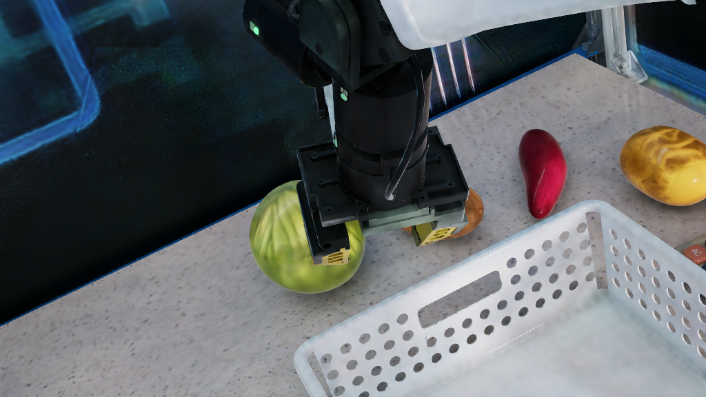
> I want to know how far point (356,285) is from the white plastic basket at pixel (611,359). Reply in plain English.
Straight-line distance, point (356,285) to the white plastic basket at pixel (611,359): 0.229 metres.
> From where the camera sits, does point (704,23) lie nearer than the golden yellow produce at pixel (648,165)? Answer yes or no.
Yes.
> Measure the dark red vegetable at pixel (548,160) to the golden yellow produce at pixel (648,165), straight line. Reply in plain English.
Between the dark red vegetable at pixel (548,160) and the golden yellow produce at pixel (648,165), the distance is 0.090 metres.
